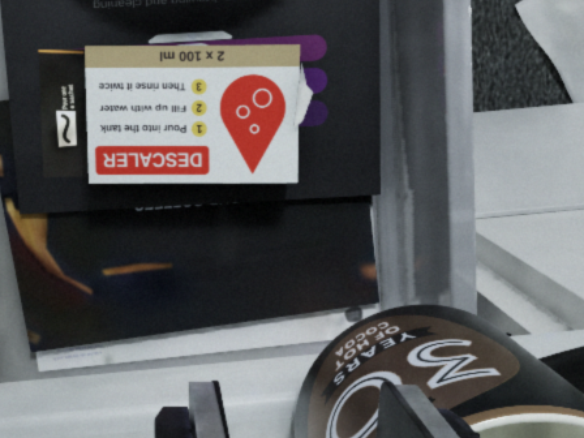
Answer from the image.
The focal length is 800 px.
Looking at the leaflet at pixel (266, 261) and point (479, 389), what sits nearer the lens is point (479, 389).
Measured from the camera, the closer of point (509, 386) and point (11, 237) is point (509, 386).
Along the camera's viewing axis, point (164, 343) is 19.1 inches out.
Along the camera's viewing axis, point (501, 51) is 47.3 inches out.
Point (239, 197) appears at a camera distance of 18.2 inches.
